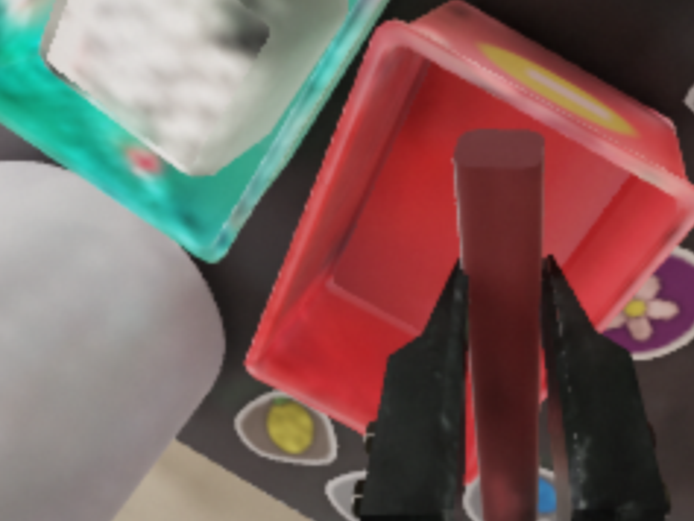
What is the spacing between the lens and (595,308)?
0.17 metres

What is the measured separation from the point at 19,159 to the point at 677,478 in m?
0.33

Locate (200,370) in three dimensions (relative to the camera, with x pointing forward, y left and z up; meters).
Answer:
(0.297, 0.060, -0.046)

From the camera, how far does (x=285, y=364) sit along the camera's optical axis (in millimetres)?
237

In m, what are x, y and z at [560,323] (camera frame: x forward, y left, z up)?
(0.101, -0.038, -0.011)

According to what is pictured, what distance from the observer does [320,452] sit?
34.3 cm

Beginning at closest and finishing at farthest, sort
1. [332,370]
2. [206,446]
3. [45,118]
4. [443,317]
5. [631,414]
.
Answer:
[631,414] → [443,317] → [45,118] → [332,370] → [206,446]

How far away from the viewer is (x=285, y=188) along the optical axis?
25.2 centimetres

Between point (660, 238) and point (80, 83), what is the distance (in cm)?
17.4

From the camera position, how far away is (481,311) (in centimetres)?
12.4

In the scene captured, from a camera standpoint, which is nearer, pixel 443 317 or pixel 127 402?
pixel 443 317

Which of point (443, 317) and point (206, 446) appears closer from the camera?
point (443, 317)

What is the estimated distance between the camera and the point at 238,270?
29.0 centimetres

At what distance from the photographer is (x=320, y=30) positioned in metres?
0.18

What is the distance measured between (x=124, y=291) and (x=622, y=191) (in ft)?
0.63

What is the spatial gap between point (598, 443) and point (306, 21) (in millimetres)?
133

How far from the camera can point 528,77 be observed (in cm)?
15.0
